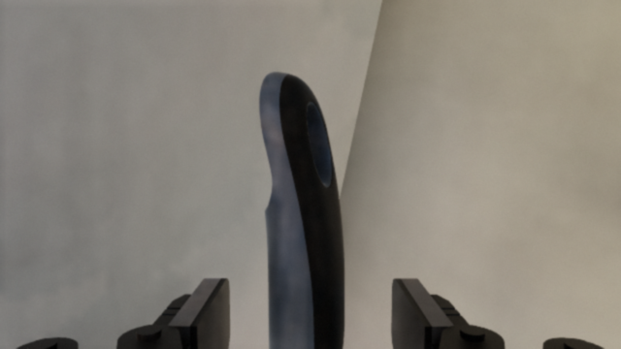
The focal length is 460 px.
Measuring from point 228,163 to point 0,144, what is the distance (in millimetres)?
128

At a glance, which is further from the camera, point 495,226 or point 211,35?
point 495,226

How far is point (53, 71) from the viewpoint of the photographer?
0.14m

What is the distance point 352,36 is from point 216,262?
0.19 meters

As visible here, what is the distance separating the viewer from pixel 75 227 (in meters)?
0.17

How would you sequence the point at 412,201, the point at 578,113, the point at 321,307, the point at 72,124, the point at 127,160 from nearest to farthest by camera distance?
the point at 321,307
the point at 72,124
the point at 127,160
the point at 578,113
the point at 412,201

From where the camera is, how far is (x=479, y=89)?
36.6 centimetres

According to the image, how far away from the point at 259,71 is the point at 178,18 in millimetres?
72

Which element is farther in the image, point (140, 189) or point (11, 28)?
point (140, 189)

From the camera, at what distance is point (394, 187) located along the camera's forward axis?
17.34 inches

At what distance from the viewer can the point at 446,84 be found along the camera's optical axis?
377 millimetres

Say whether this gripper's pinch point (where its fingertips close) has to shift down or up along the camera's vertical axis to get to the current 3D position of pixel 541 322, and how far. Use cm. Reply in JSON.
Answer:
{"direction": "down", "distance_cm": 9.5}

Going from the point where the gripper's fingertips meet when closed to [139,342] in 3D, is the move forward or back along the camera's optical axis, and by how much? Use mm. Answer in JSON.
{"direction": "back", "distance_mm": 44}

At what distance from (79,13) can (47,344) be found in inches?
4.01

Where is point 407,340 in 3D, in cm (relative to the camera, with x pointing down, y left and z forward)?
(4.3, -2.5, 11.9)

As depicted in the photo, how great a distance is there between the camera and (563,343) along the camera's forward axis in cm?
9.1

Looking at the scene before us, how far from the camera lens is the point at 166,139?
0.20 meters

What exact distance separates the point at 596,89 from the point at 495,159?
3.48 inches

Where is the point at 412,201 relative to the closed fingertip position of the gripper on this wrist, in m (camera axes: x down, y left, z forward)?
(-0.016, -0.097, 0.301)

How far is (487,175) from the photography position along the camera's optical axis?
391 mm

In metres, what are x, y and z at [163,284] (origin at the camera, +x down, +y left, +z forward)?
(0.058, 0.077, 0.242)

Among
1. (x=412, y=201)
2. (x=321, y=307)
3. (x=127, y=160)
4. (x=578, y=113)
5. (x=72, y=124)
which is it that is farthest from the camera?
(x=412, y=201)

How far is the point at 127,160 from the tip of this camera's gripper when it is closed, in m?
0.10

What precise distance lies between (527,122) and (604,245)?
11.9 centimetres

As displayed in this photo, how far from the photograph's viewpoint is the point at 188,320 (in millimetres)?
104

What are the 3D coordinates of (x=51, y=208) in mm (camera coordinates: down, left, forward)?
(12, 90, 161)

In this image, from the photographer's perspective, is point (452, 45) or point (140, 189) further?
point (452, 45)
